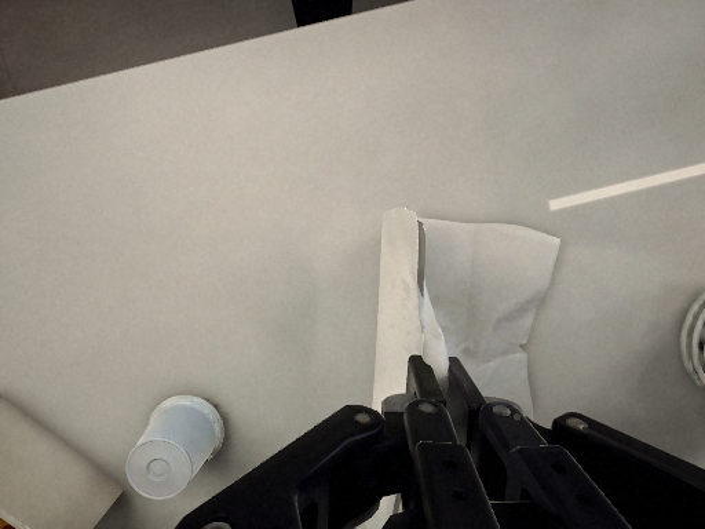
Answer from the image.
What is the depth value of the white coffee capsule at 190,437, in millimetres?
257 mm
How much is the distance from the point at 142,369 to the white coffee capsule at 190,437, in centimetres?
6.4 cm
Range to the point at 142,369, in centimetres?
29.0 cm
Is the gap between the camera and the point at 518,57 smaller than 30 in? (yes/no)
Yes
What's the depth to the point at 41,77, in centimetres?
108.0 cm
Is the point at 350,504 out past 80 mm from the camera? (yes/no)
Yes
